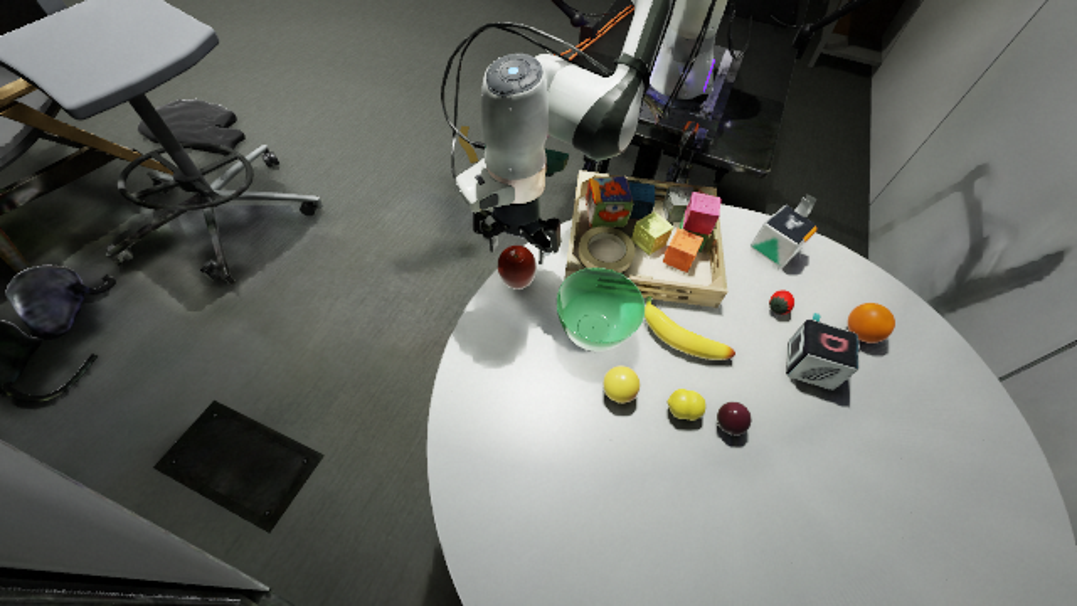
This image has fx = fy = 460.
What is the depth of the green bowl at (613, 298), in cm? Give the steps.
Physical size: about 14.9 cm
Edges: (557, 309), (644, 309)
Apparent size = 644 - 557 = 87 px
Distance from the camera = focal length * physical size / apparent size = 460 * 14.9 / 87 = 78.8 cm
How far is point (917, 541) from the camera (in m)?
0.657
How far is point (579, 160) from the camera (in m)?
2.236
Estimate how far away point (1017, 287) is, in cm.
111.4
